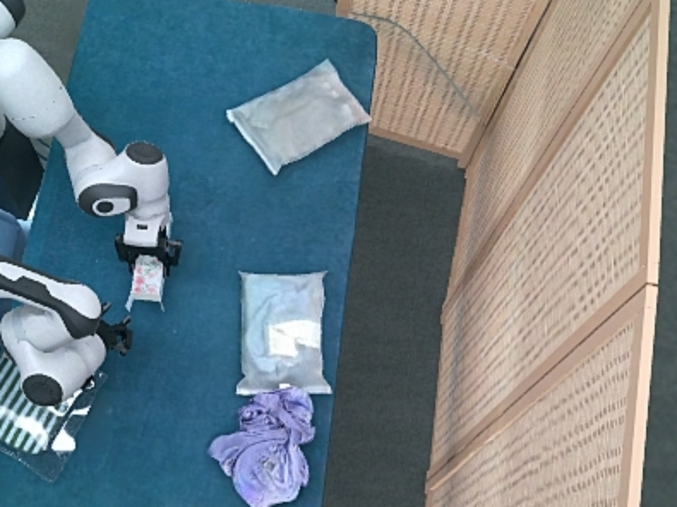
Of the two, pixel (9, 60) and the frosted bag located at (295, 348), the one nearest the camera is pixel (9, 60).
Pixel (551, 95) sits 2.15 m from the camera.
The direct distance between the floral toothpaste box located at (144, 273) and the frosted bag located at (295, 348) works out to 0.35 m.
Along the camera's viewing axis, the purple cloth located at (259, 466) is 2.09 m out.
Along the camera's viewing axis, the floral toothpaste box located at (144, 273) is 2.21 m out.
